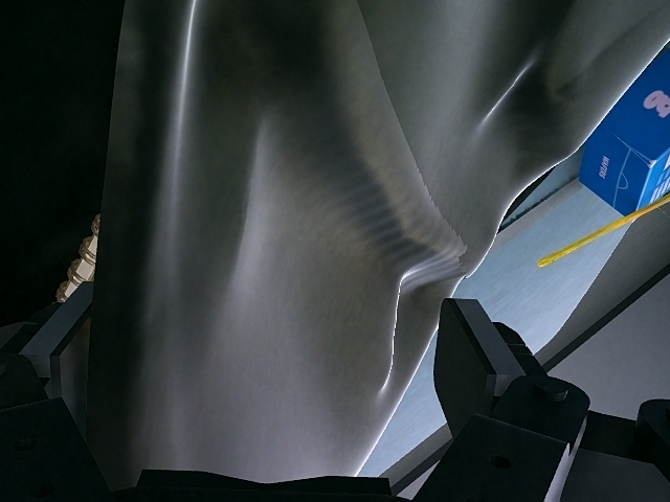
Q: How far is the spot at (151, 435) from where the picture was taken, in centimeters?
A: 13.1 centimeters
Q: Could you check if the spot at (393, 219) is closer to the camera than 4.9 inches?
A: No
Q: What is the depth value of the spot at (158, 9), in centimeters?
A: 11.1 centimeters
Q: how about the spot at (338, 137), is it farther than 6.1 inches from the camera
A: Yes
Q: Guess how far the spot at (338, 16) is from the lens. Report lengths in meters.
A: 0.157 meters
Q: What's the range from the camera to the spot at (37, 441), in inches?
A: 3.1 inches
